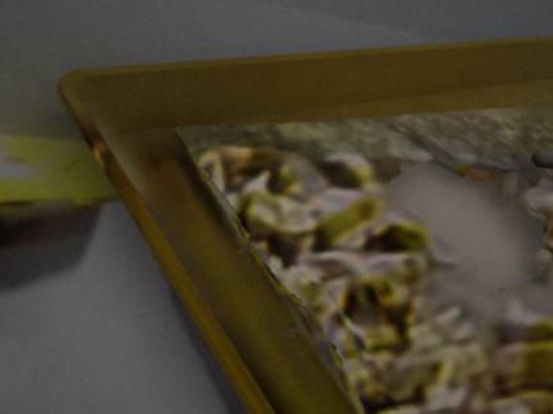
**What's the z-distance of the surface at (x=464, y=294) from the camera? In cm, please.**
16.3 cm

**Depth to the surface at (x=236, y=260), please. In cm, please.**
15.3 cm

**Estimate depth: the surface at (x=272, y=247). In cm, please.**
15.4 cm

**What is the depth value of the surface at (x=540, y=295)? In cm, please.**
17.1 cm

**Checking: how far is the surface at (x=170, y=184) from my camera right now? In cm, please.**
16.0 cm

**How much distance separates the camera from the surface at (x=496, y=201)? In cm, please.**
20.0 cm

